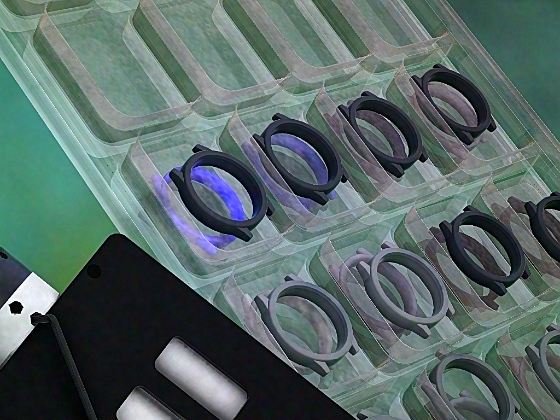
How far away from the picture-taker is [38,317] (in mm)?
641

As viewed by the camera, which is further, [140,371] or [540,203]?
[540,203]

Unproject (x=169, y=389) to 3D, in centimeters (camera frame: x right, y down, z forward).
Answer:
(-4.1, 6.6, 65.6)

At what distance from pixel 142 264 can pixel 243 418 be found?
6.9cm

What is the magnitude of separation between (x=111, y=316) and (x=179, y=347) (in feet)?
0.096

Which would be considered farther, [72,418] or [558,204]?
[558,204]

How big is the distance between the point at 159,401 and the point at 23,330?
0.187 ft

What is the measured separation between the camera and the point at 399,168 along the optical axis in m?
1.036

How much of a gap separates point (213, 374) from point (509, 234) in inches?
16.39

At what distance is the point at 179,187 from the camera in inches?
36.67

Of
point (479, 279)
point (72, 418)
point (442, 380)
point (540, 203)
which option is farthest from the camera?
point (540, 203)

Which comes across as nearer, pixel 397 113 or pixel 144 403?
pixel 144 403

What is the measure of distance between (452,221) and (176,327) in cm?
39.5

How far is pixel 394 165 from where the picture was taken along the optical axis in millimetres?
1034

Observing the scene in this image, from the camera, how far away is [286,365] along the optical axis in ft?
2.209

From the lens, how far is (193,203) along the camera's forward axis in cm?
92.3

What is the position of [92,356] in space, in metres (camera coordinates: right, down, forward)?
(-0.069, 0.054, 0.651)

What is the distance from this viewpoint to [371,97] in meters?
1.060

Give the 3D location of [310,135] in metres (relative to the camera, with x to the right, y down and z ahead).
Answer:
(0.017, -0.042, 1.013)

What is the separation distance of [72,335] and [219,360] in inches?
2.21

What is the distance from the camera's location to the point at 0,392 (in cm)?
63.6

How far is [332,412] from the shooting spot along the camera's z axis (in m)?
0.673

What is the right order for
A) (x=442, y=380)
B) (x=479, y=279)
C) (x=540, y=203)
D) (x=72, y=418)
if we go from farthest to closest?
(x=540, y=203), (x=479, y=279), (x=442, y=380), (x=72, y=418)
